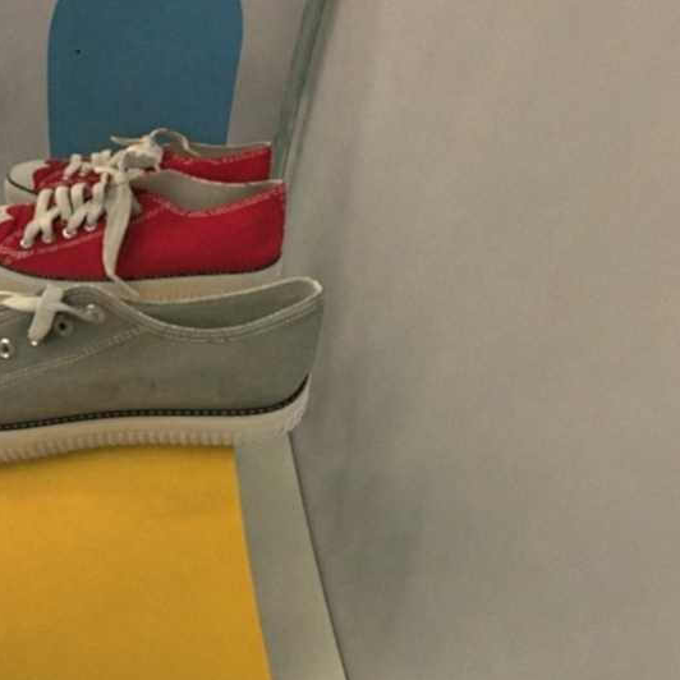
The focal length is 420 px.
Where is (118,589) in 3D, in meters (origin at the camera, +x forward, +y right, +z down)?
(0.142, -0.094, 0.107)

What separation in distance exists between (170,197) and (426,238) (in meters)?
0.182

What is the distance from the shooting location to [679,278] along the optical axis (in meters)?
0.098

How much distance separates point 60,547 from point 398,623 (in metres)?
0.231

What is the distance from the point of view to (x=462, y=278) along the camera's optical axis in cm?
20.9

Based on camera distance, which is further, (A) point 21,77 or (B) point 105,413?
(A) point 21,77

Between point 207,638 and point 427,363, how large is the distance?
18.2 cm

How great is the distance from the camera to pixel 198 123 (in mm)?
383

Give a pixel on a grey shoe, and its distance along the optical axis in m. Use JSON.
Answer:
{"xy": [125, 386], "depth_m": 0.167}

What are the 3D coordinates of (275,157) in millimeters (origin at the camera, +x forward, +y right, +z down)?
(537, -89, -248)

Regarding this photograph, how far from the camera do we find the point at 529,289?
0.163 m

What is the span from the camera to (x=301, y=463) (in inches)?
20.24

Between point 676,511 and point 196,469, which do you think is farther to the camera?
point 196,469

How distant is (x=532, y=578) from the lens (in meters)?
0.150

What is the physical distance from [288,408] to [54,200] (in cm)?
22.4

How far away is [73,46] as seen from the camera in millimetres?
282

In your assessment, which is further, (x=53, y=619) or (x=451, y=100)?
(x=451, y=100)

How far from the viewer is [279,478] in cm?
50.2
